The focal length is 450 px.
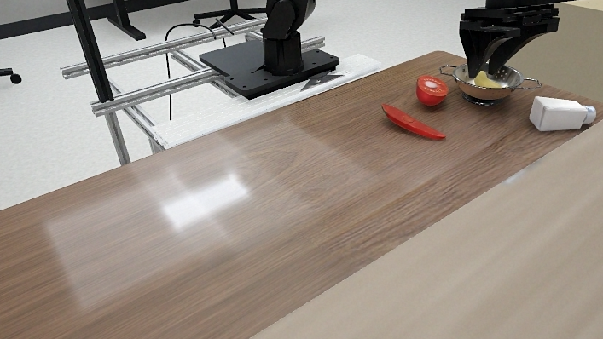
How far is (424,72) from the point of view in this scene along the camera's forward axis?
0.768m

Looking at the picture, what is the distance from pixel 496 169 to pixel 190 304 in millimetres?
375

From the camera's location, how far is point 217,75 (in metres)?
0.836

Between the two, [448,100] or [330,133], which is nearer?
[330,133]

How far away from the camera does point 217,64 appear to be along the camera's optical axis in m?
0.819

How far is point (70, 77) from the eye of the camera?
2.840 ft

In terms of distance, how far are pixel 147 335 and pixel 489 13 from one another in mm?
551

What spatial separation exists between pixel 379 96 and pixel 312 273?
1.229 ft

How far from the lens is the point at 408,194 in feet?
1.633

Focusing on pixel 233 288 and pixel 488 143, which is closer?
pixel 233 288

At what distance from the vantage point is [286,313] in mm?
376

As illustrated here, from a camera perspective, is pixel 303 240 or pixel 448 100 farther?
pixel 448 100

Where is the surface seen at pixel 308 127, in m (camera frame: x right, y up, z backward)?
(0.010, 0.059, -0.630)

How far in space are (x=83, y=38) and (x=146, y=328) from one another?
0.480m

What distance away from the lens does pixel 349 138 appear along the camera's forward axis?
1.972ft

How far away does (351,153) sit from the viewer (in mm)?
570

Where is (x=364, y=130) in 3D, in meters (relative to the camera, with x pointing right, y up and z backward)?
(0.087, 0.053, -0.616)
